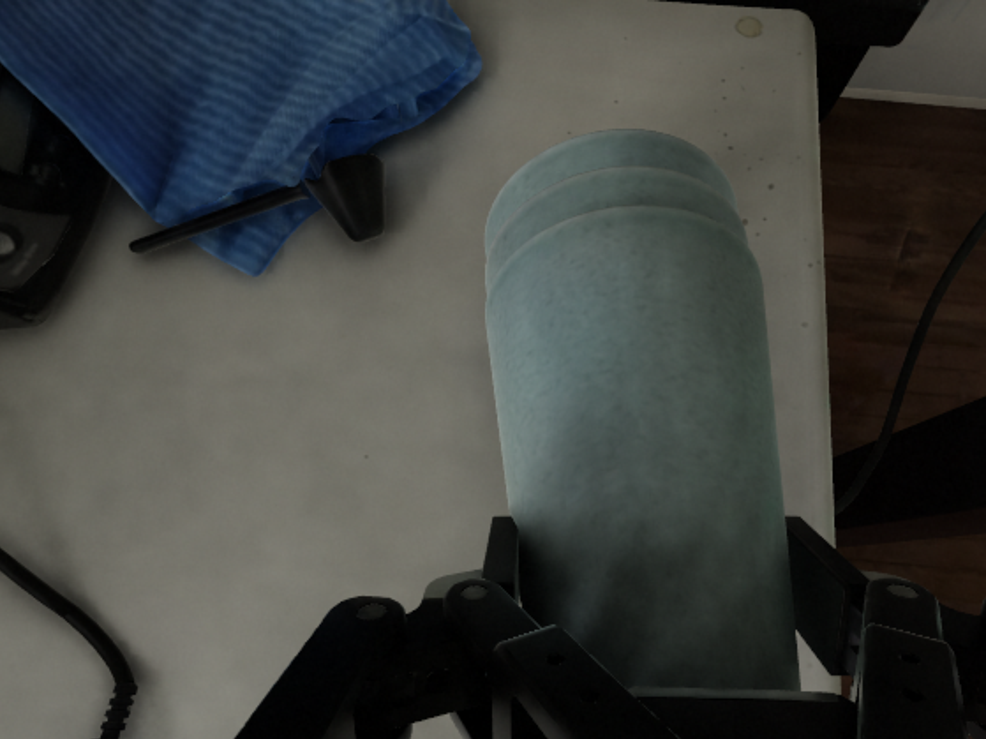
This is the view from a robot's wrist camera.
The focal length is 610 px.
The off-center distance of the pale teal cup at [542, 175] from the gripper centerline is 2.6 cm left.
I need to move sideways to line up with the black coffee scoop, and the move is 10.4 cm left.
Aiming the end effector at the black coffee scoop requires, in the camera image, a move up.
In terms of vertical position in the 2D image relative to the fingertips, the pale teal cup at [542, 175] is further up.
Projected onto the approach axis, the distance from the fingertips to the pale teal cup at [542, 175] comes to 3.9 cm.
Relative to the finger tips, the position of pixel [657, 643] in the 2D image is lower.
